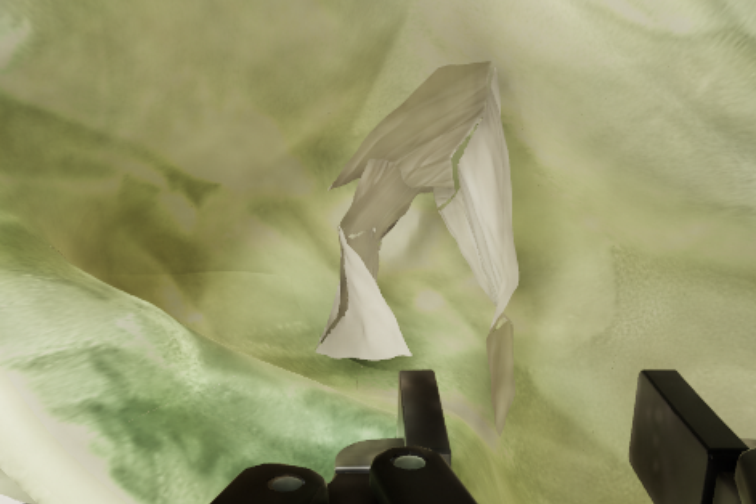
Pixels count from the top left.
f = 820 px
- From the tips of the fingers, how far is it to the white paper towel at column 432, row 140?
- 4.9 in
- Is the spot at column 723, row 360 less than 3 in from the gripper's fingertips? Reply YES or NO.
- NO
- Operator check: the spot at column 177, row 29 left or right of TCP?
- left
